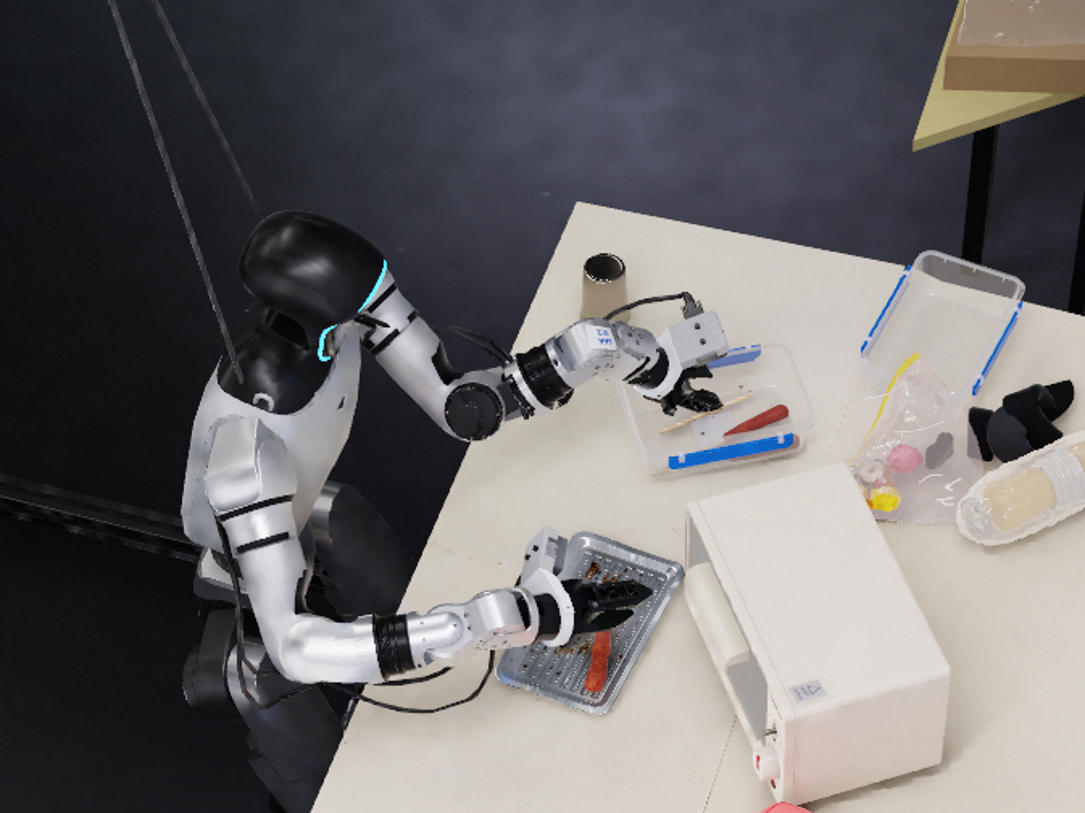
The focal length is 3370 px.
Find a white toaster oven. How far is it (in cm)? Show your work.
Pixel: (868, 647)
Edges: (756, 484), (878, 782)
Span in pixels = √((878 - 756)² + (782 - 484)²) = 322 px
Real span ≈ 33.5 cm
Distance = focal length · real span / span in pixels = 3370 · 33.5 / 322 = 350.6 cm
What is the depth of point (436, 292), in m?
4.989
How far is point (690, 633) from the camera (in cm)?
363.0
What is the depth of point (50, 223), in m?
5.092
